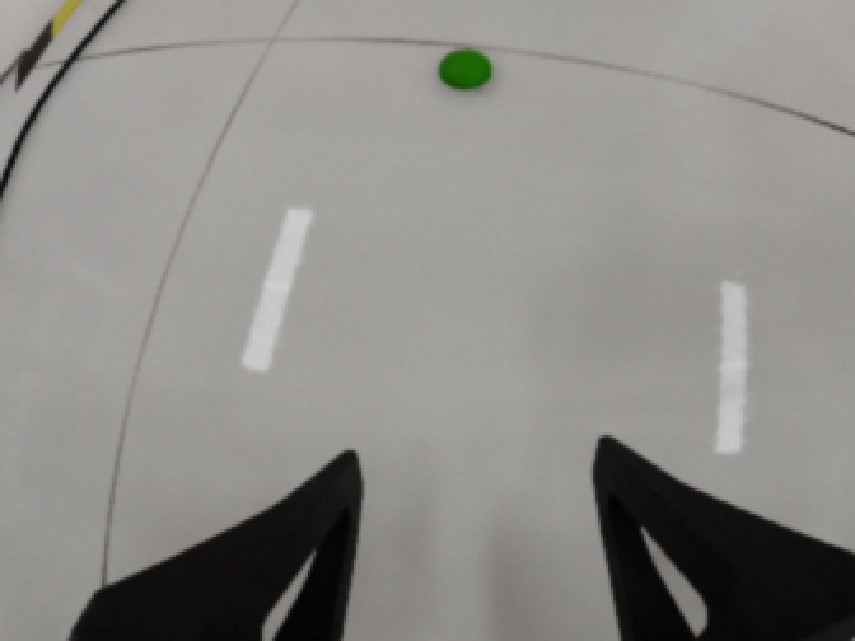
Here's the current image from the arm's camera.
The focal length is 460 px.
I'm trying to aim at the small green disc — tell me the sideways and up/down shift. Tell me briefly.
0.4 centimeters left and 10.3 centimeters up to line up with the small green disc.
Is the point at (556,553) to the gripper's left or to its right? Tell me briefly.
I'd say right.
I need the approach-axis distance from the fingertips to the small green disc. Tell me briefly.
Roughly 17.2 centimeters.
Along the approach direction, how far is the point at (556,553) past the fingertips? Tell me briefly.
2.7 centimeters ahead.
What left/right and up/down correction puts the point at (400,253) dead ahead of the jaws? Tell me briefly.
That's 3.3 centimeters left and 2.0 centimeters up.
Along the gripper's forward direction, how far do the fingertips have left to the point at (400,253)? Tell me briefly.
About 11.3 centimeters, forward only.
